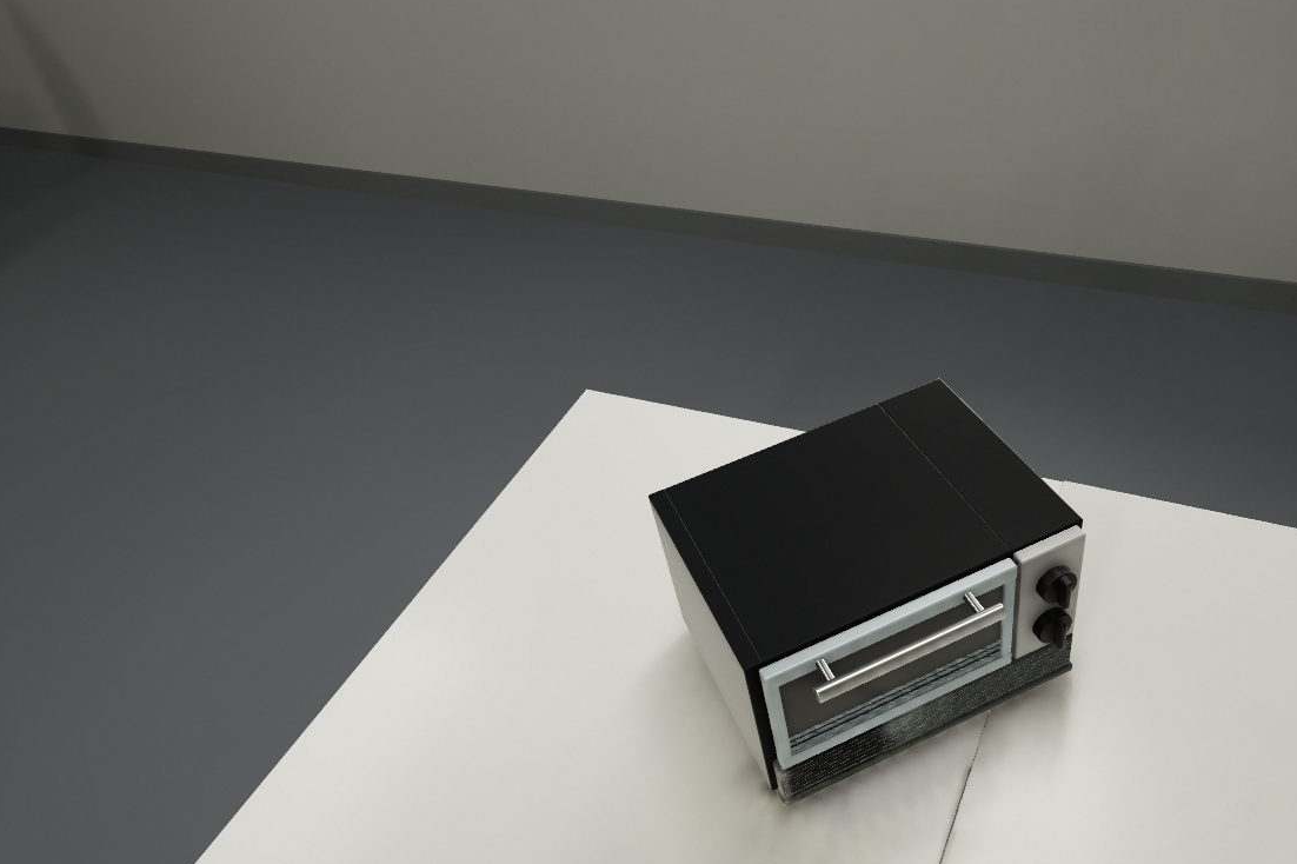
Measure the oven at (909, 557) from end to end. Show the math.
True span ~ 32.1 cm
Edges: (703, 657), (1053, 489)
Span in the image = sqrt((1053 - 703)**2 + (657 - 489)**2) = 388 px
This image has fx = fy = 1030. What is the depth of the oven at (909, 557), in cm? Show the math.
Depth = focal length * true span / span in the image = 1030 * 32.1 / 388 = 85.2 cm
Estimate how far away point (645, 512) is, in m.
1.148
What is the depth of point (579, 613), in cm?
105.5
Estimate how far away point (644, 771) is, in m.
0.913
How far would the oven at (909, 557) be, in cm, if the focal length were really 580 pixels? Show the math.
Depth = focal length * true span / span in the image = 580 * 32.1 / 388 = 48.0 cm
